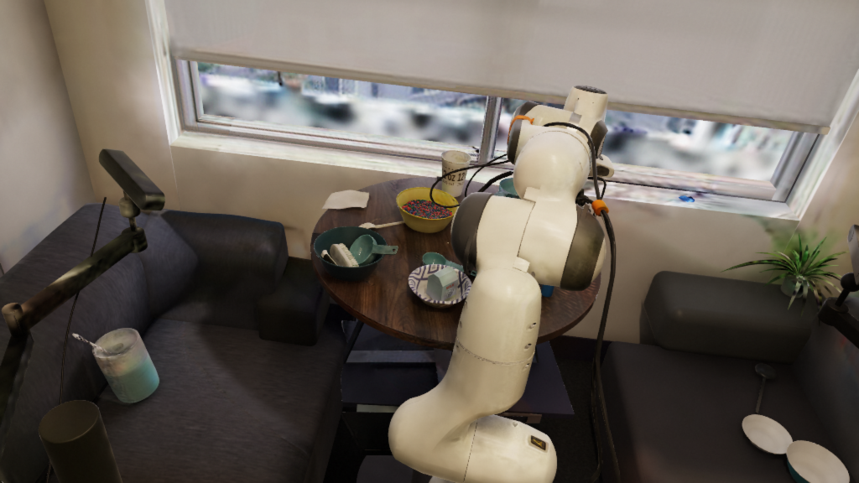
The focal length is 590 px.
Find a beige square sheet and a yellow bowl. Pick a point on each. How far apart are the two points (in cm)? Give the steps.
Beige square sheet: pixel (357, 198), depth ≈ 172.8 cm
Yellow bowl: pixel (415, 194), depth ≈ 169.3 cm
Difference in the image plane ≈ 17.2 cm
Depth difference = 172.8 − 169.3 = 3.5 cm
Total distance = √(difference in the image plane² + depth difference²) = √(17.2² + 3.5²) = 17.6 cm
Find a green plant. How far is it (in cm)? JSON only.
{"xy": [791, 288], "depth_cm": 228.6}
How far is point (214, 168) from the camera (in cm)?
237.6
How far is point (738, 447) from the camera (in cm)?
192.6
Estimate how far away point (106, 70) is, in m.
2.18
